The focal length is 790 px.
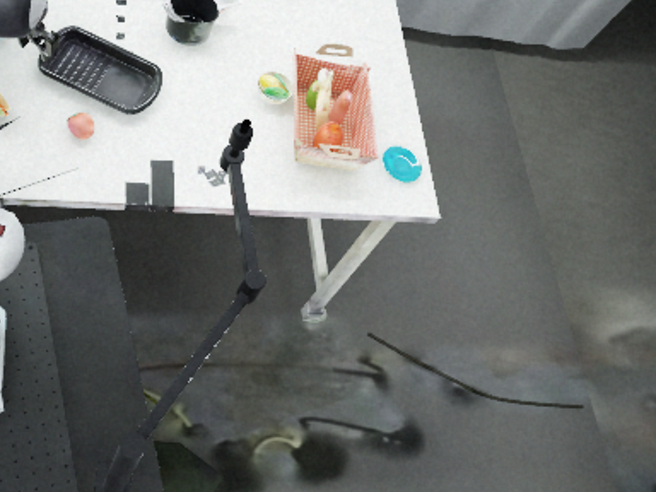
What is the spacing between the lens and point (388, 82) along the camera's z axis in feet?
6.380

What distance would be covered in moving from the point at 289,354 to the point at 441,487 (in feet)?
1.958

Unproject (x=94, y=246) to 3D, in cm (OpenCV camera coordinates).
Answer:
(-44.9, 0.2, 149.7)

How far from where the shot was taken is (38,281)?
4.654 ft

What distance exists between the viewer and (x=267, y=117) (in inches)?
70.08

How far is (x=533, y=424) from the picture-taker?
2542 mm

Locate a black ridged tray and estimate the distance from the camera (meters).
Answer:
[87, 74], 1.674 meters

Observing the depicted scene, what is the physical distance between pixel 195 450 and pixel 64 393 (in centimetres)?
86.6

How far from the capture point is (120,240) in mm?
2361

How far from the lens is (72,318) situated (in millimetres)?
1421

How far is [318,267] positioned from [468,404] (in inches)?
26.54

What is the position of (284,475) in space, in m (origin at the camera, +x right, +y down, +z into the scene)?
(-0.123, 0.646, 2.210)

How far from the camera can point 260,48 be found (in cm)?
186.2

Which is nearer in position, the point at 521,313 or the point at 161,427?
the point at 161,427

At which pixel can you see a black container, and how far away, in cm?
[193, 17], 183.4 cm

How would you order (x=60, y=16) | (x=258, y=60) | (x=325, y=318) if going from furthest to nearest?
(x=325, y=318), (x=258, y=60), (x=60, y=16)

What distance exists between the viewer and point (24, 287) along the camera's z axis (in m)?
1.405

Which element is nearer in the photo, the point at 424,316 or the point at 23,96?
the point at 23,96

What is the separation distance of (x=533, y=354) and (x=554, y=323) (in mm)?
156
